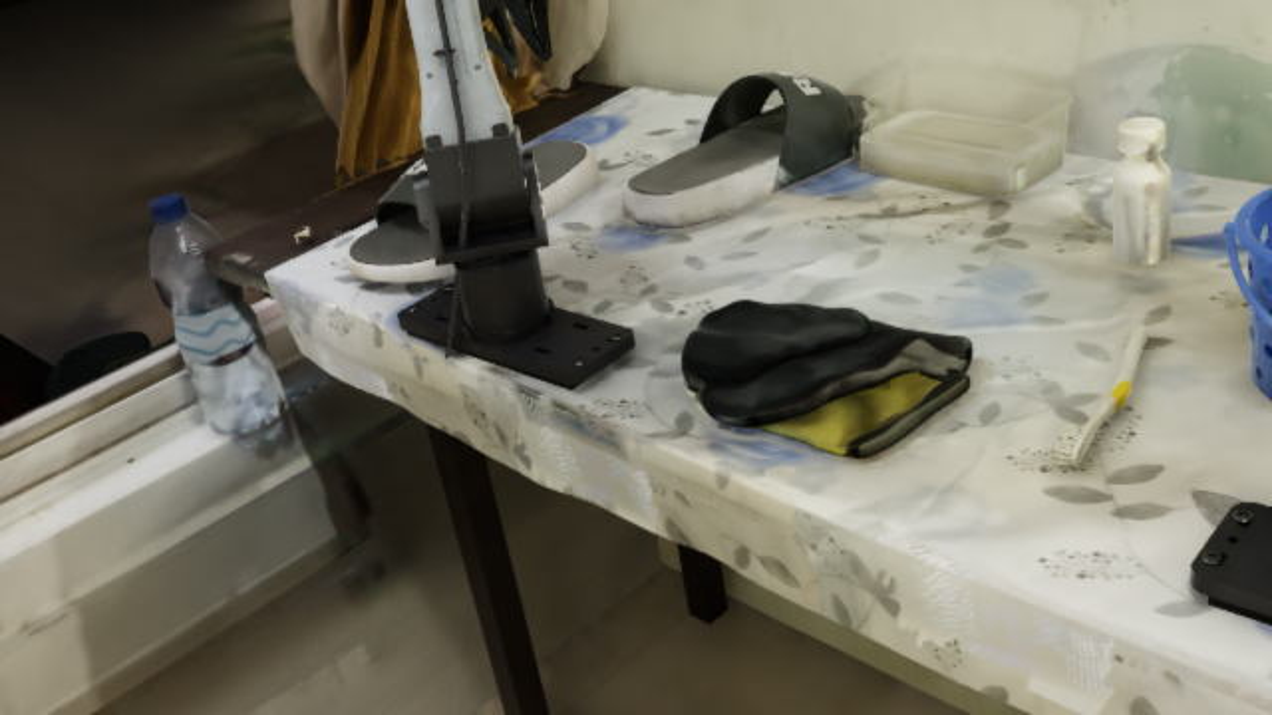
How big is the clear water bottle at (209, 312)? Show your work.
Physical span ≈ 23.0 cm
Endpoints: (175, 220), (254, 430)
Span in pixels = √((254 − 175)² + (430 − 220)²) = 224 px
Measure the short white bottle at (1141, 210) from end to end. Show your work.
Physical span ≈ 7.9 cm
Endpoints: (1141, 157), (1141, 265)
Span in pixels = 265 − 157 = 108 px
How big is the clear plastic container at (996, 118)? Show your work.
Physical span ≈ 16.9 cm
Endpoints: (866, 120), (1064, 147)
Span in pixels = √((1064 − 866)² + (147 − 120)²) = 200 px
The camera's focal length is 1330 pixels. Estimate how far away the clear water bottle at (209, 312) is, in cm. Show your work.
Depth = focal length × physical span ÷ span in pixels = 1330 × 23.0 ÷ 224 = 136.6 cm
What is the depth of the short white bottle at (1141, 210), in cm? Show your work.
Depth = focal length × physical span ÷ span in pixels = 1330 × 7.9 ÷ 108 = 97.3 cm
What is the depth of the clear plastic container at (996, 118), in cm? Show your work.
Depth = focal length × physical span ÷ span in pixels = 1330 × 16.9 ÷ 200 = 112.4 cm
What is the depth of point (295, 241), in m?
1.27
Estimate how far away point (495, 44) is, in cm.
123.8
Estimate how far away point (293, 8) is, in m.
1.36
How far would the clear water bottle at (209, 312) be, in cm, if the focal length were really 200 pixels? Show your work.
Depth = focal length × physical span ÷ span in pixels = 200 × 23.0 ÷ 224 = 20.5 cm
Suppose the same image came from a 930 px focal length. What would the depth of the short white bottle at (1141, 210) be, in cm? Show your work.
Depth = focal length × physical span ÷ span in pixels = 930 × 7.9 ÷ 108 = 68.0 cm
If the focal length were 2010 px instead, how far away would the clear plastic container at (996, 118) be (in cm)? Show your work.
Depth = focal length × physical span ÷ span in pixels = 2010 × 16.9 ÷ 200 = 169.8 cm
